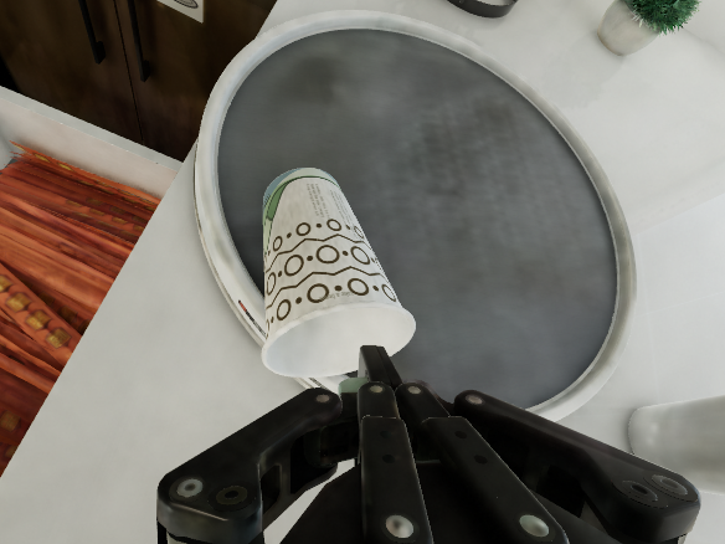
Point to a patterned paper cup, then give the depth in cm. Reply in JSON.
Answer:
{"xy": [319, 291], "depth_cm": 18.7}

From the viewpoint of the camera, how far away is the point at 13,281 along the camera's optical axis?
0.327 m

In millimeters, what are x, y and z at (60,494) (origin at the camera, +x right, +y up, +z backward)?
(-180, -132, -193)

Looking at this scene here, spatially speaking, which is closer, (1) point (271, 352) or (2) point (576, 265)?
(1) point (271, 352)

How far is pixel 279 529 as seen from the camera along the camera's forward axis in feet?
0.757

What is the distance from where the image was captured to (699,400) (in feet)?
1.150

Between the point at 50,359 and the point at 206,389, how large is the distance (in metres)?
0.193

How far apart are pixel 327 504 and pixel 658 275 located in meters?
0.567

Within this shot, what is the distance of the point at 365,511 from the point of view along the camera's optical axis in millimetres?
69

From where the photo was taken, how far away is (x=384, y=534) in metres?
0.064

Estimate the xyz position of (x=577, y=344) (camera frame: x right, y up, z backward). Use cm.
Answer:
(19.7, -7.1, -36.8)

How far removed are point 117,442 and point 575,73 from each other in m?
0.751

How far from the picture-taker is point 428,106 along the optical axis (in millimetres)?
428

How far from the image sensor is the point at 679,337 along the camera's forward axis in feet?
1.547

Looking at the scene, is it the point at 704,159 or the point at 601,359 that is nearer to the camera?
the point at 601,359

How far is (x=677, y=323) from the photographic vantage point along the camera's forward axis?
0.480 m

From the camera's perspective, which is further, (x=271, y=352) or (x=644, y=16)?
(x=644, y=16)

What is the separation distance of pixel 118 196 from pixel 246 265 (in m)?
0.252
